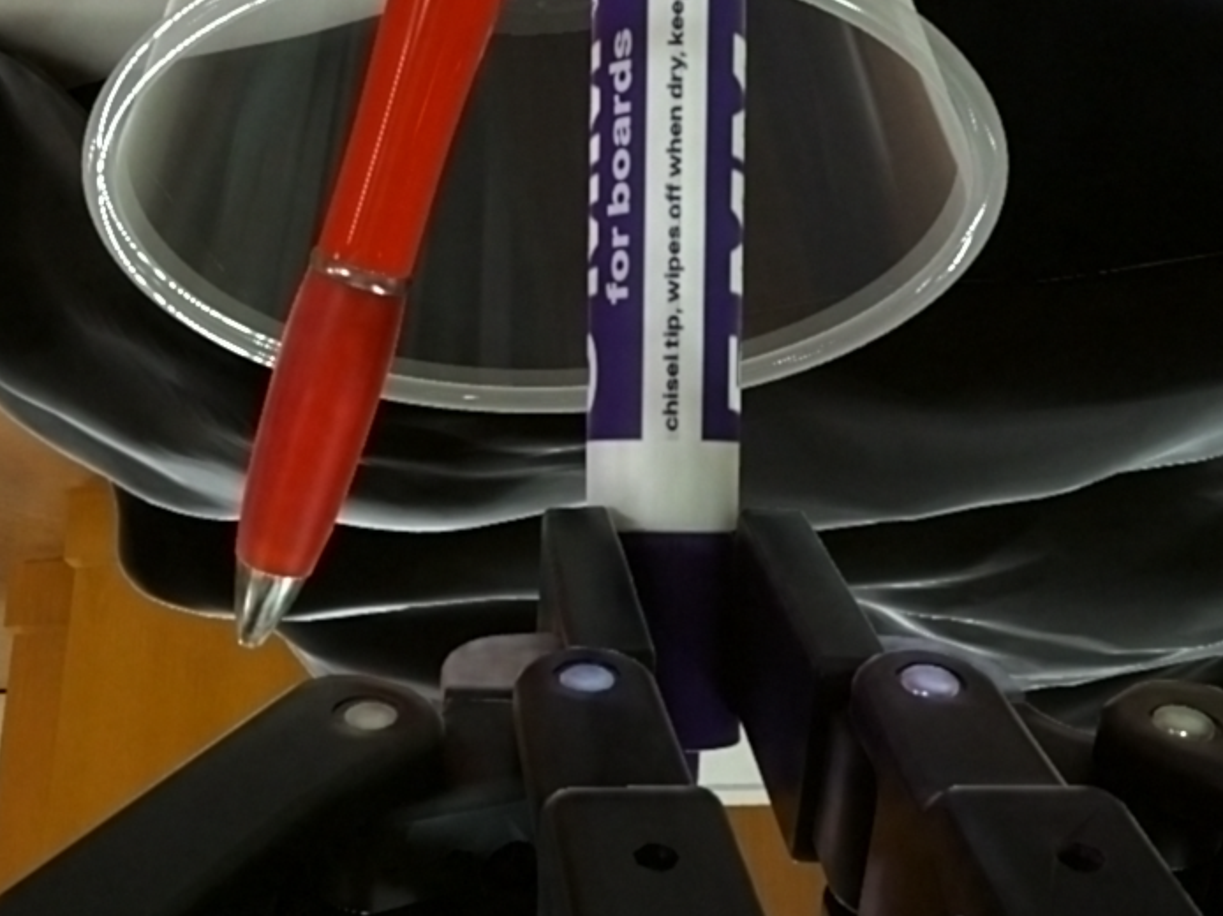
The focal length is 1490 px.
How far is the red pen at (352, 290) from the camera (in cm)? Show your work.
Physical size ~ 1.3 cm
Edges: (305, 275), (403, 306)
Apparent size = sqrt((403 - 305)**2 + (306 - 275)**2) = 103 px
Depth = focal length * physical size / apparent size = 1490 * 1.3 / 103 = 18.8 cm
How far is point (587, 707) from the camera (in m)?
0.118
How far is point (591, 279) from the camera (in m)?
0.169
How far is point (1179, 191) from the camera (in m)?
0.252
